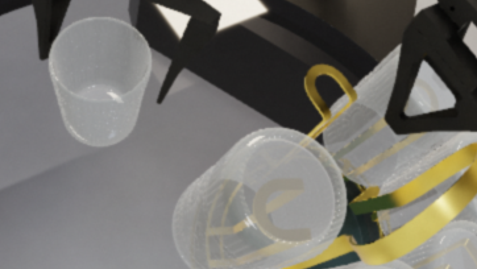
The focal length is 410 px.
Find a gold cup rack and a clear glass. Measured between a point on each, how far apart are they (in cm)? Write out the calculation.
Gold cup rack: pixel (424, 226), depth ≈ 15.3 cm
Clear glass: pixel (87, 71), depth ≈ 36.7 cm
Offset in the image plane ≈ 21.8 cm
Depth offset = 36.7 - 15.3 = 21.4 cm
Distance = √(offset in the image plane² + depth offset²) = √(21.8² + 21.4²) = 30.5 cm
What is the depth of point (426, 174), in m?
0.234
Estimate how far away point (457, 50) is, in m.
0.167
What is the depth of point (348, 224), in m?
0.363
